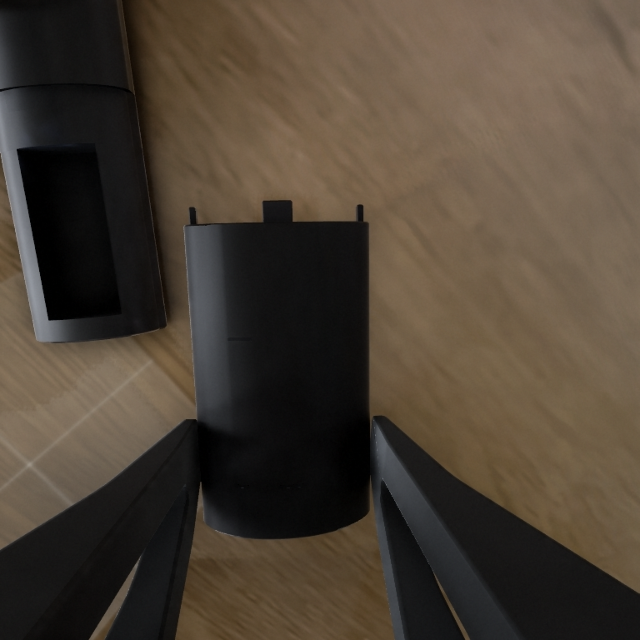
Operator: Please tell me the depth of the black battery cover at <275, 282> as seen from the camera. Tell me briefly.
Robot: About 9.5 cm.
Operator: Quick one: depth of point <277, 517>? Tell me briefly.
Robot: Looks like 10.4 cm.
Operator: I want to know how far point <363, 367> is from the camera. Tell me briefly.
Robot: Approximately 10.6 cm.
